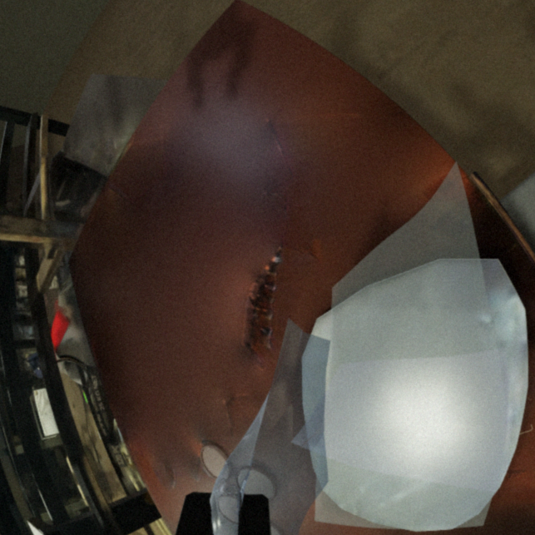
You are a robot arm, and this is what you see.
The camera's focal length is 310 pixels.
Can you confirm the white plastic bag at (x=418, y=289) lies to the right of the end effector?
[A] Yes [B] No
[A]
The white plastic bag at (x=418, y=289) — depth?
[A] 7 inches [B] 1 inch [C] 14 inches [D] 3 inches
[A]
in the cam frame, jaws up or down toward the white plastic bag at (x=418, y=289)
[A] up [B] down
[A]
